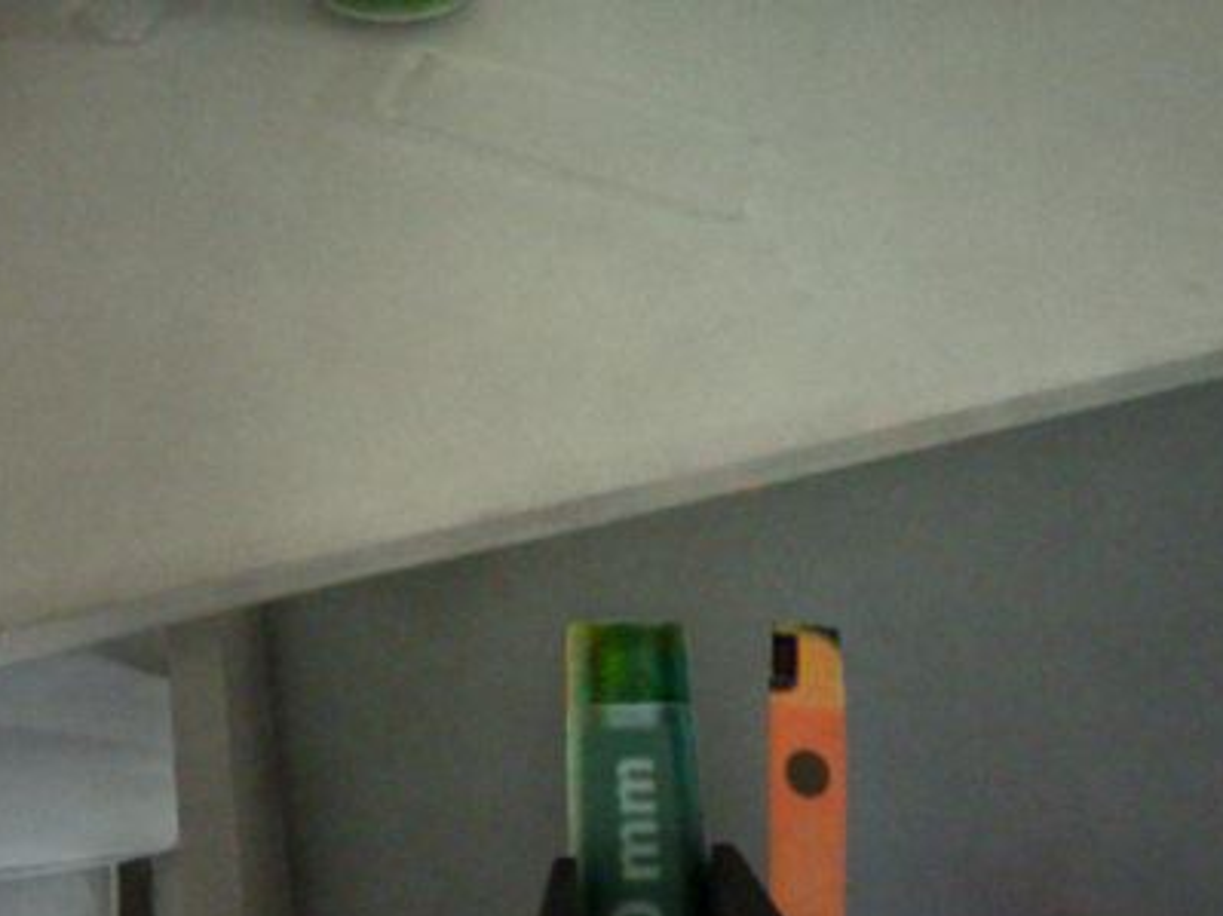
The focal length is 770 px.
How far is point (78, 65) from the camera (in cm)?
18.4
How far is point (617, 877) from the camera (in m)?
0.12
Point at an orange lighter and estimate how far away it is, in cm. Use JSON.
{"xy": [798, 706], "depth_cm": 19.0}
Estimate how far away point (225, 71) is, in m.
0.18
